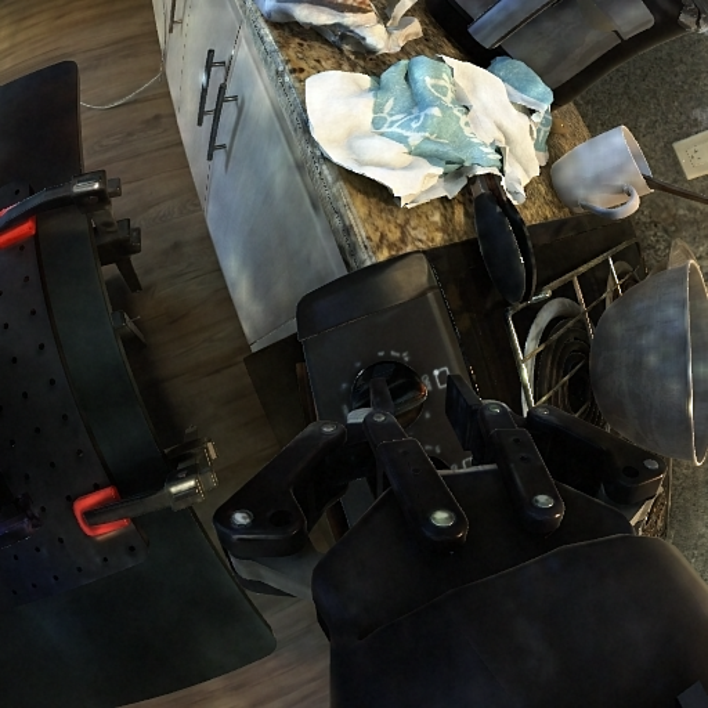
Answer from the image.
Find out if the white mug near column 604, row 177 is farther than 0.5 meters from the camera
Answer yes or no.

No

Less than 0.1 meters from the camera: is that where the wire rack near column 510, row 328 is? Answer yes or no.

No

Depth estimate for the surface at column 172, row 249, please.

Approx. 0.956 meters

How far is the surface at column 339, row 31 from where the picture was taken?

Approx. 0.221 meters

Of the two, the surface at column 492, row 20 and the surface at column 707, row 217, which is closest to the camera?

The surface at column 492, row 20

The surface at column 295, row 398 — depth?

Approx. 0.495 meters

Report the depth value at the surface at column 616, row 50.

Approx. 0.220 meters

